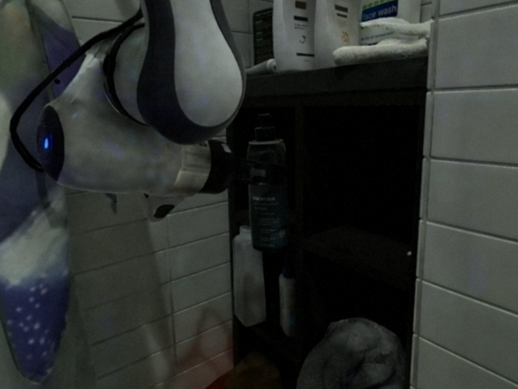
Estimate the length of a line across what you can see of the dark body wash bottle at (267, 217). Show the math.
Physical size ≈ 6.3 cm
Opposite edges: (250, 218), (288, 216)
Size in pixels = √((288 − 250)² + (218 − 216)²) = 38 px
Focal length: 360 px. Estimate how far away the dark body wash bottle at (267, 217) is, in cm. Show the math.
Distance from the camera = focal length × physical size / size in pixels = 360 × 6.3 / 38 = 59.7 cm
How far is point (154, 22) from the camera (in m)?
0.267
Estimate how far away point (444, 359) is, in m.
0.425
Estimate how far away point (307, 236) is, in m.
0.646
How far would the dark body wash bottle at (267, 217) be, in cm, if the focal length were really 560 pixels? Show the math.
Distance from the camera = focal length × physical size / size in pixels = 560 × 6.3 / 38 = 92.8 cm
